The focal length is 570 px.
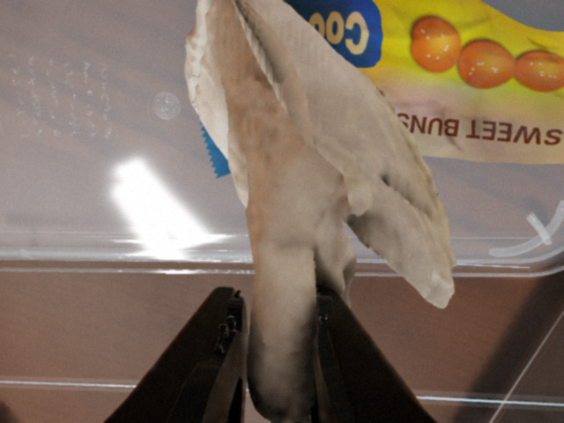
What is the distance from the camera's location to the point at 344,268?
0.08m

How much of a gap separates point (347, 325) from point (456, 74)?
124mm

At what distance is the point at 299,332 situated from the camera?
0.07 metres

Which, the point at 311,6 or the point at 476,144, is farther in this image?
the point at 476,144

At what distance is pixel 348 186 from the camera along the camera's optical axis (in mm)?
81

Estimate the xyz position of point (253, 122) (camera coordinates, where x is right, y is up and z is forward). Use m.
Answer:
(-0.005, 0.015, 0.094)

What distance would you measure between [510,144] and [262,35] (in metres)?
0.10

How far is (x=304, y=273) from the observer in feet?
0.25

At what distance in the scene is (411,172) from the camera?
9.9 centimetres

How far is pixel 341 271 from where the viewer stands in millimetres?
81

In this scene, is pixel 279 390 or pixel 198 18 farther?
pixel 198 18

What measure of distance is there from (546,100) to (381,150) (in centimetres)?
10.8

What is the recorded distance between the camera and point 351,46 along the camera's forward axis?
0.16 m

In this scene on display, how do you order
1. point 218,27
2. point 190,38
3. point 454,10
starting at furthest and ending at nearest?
point 454,10 → point 190,38 → point 218,27

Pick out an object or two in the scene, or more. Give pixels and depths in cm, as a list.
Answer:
- larger white tissue (300, 143): 8.4 cm
- clear plastic container (141, 256): 20.5 cm

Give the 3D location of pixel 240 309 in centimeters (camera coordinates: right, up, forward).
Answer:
(-0.6, -1.3, 7.9)

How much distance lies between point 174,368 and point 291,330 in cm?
1.7

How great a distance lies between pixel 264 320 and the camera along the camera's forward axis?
7.5 cm
